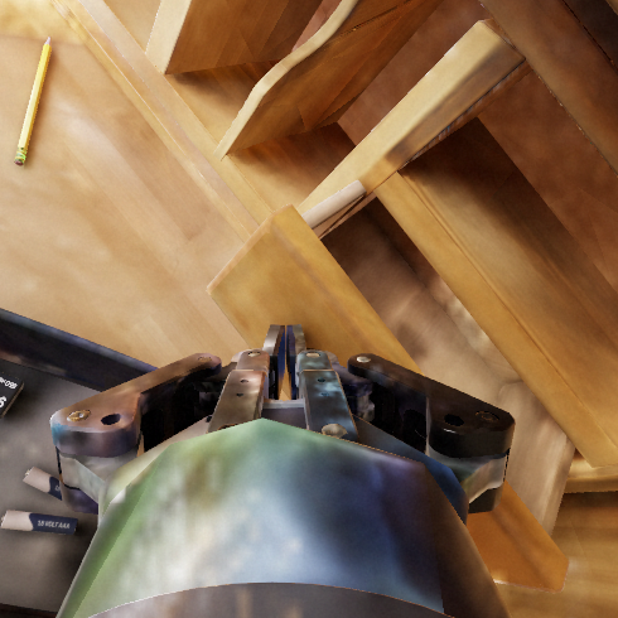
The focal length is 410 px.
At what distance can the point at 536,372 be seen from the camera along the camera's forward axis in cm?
22.8

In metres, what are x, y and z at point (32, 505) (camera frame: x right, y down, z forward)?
(-0.186, 0.131, 0.274)

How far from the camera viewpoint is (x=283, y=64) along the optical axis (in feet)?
0.748

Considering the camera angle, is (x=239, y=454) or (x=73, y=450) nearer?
(x=239, y=454)

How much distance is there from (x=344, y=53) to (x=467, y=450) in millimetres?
244

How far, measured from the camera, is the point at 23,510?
27.1 cm

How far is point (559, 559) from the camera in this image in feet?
0.632

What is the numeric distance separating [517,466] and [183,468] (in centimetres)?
23.9

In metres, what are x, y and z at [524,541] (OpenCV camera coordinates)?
(0.091, 0.099, 0.186)

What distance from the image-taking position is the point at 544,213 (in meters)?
0.300

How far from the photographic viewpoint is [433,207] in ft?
0.720

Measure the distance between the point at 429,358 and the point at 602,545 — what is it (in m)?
0.174

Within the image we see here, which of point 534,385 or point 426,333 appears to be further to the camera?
point 426,333

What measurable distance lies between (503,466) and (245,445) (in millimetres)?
85

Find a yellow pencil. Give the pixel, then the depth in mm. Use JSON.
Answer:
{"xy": [19, 160], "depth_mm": 347}

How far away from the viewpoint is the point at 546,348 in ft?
0.744

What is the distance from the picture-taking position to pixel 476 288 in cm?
22.3

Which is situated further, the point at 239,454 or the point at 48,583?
the point at 48,583
